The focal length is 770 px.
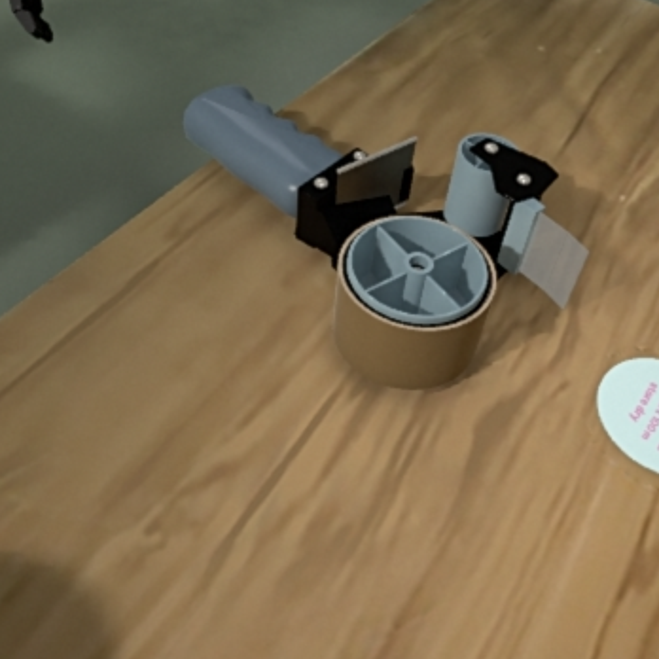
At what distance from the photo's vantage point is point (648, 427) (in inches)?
15.52

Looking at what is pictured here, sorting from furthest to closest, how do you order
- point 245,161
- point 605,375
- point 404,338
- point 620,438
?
1. point 245,161
2. point 605,375
3. point 620,438
4. point 404,338

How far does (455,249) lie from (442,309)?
3.6 centimetres

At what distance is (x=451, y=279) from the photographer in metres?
0.412

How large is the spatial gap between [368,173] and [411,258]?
0.084 meters

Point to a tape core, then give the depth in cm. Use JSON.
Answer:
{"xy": [375, 355], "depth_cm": 38.2}

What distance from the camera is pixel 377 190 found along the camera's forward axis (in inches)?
18.17

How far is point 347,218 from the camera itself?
17.77 inches

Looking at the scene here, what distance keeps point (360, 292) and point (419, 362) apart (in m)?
0.046

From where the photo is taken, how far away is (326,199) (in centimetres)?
44.2

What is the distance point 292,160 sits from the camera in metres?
0.458

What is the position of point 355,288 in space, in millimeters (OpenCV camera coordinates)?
(14, -20, 373)

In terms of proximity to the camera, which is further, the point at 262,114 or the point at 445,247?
the point at 262,114

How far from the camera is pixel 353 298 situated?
369 mm

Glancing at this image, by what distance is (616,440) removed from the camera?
1.273 feet

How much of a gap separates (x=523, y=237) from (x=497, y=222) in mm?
41

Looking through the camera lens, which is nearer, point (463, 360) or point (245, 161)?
point (463, 360)

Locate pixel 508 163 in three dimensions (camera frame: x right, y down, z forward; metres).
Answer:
(0.105, -0.097, 0.437)
